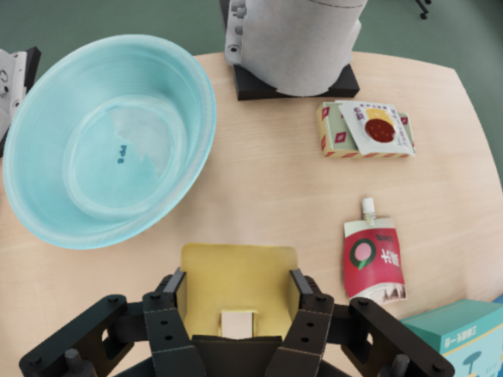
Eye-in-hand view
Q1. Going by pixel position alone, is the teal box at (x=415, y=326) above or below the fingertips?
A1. Below

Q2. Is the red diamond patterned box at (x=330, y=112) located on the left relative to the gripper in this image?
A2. No

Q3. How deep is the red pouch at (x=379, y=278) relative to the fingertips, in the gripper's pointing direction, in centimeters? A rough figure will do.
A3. Approx. 12 cm

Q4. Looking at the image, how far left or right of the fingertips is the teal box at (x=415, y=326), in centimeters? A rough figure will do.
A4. 22 cm right

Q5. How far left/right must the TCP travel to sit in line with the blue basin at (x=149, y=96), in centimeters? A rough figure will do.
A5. 12 cm left

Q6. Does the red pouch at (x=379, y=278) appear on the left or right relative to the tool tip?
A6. Right

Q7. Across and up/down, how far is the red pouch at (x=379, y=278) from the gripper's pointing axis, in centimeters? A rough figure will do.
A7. 17 cm right, 5 cm down

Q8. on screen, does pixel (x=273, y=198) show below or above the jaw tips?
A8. Above

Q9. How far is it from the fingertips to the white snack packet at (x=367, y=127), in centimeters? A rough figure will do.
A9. Approx. 27 cm

